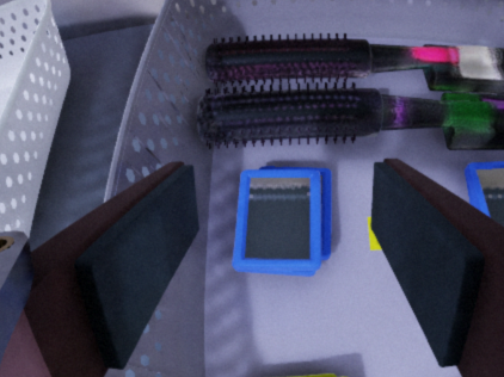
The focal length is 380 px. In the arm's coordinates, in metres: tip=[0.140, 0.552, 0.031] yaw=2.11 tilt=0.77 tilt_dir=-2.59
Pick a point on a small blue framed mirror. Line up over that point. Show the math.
Small blue framed mirror: at (264, 215)
Where the gripper would land: (291, 279)
Offset right in the picture ~ -0.012 m
Offset up in the picture ~ 0.028 m
Picture right, in the arm's axes = (cos(yaw), sin(yaw)) = (cos(2.11), sin(2.11)) = (-0.513, 0.858)
Picture up, in the arm's axes = (-sin(yaw), cos(yaw)) = (-0.858, -0.513)
Move = offset right * picture right + offset up * picture up = -0.012 * (-0.513, 0.858) + 0.028 * (-0.858, -0.513) = (-0.018, -0.025) m
Goal = tip + move = (0.140, 0.552) + (-0.018, -0.025) = (0.122, 0.527) m
Distance to move = sqrt((-0.018)**2 + (-0.025)**2) = 0.031 m
Lined up to begin with (within 0.02 m)? 0.031 >= 0.02, so no
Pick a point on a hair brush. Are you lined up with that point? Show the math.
Hair brush: at (299, 61)
Where the gripper would land: (291, 279)
Offset right in the picture ~ 0.007 m
Offset up in the picture ~ 0.134 m
Picture right, in the arm's axes = (cos(yaw), sin(yaw)) = (cos(2.11), sin(2.11)) = (-0.513, 0.858)
Picture up, in the arm's axes = (-sin(yaw), cos(yaw)) = (-0.858, -0.513)
Move = offset right * picture right + offset up * picture up = 0.007 * (-0.513, 0.858) + 0.134 * (-0.858, -0.513) = (-0.119, -0.063) m
Goal = tip + move = (0.140, 0.552) + (-0.119, -0.063) = (0.021, 0.489) m
Distance to move = sqrt((-0.119)**2 + (-0.063)**2) = 0.135 m
Lined up (within 0.02 m)? 0.135 >= 0.02, so no
